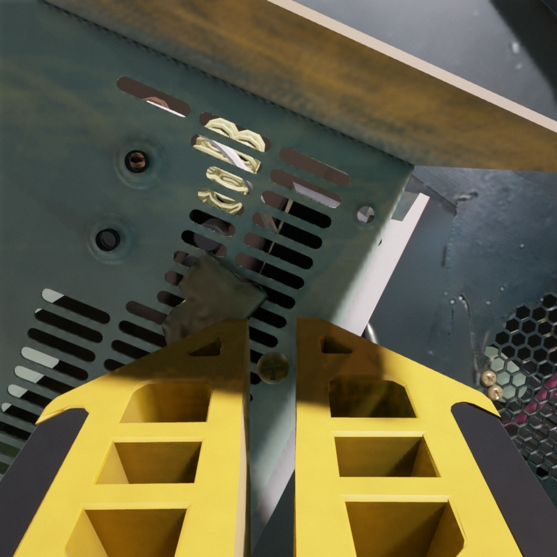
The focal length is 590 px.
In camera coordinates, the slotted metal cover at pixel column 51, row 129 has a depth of 12.7 cm.
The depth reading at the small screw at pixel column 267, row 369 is 10.8 cm.
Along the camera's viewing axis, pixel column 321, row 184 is 12.8 cm out.
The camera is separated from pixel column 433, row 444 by 6.8 cm.
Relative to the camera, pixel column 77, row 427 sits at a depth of 7.2 cm.
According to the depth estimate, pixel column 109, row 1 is 8.0 cm from the camera.
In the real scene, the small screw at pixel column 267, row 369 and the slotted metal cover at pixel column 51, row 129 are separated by 7.0 cm, point to point.
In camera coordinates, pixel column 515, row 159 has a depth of 6.4 cm.
